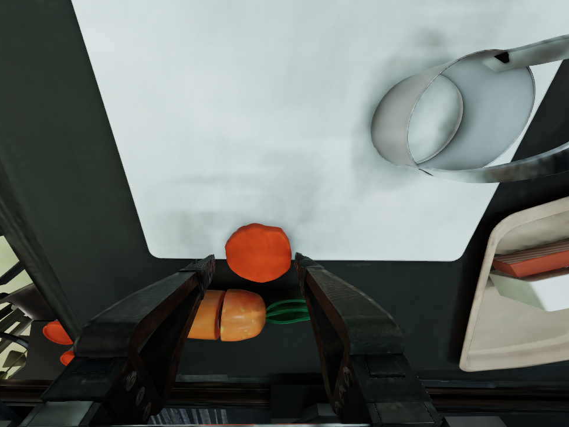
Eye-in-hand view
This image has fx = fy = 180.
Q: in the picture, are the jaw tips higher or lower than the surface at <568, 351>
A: higher
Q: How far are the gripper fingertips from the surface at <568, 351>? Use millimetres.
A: 379
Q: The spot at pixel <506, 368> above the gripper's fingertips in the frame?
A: no
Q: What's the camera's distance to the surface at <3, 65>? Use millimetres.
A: 111
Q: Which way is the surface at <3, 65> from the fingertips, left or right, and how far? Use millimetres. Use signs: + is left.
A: 152
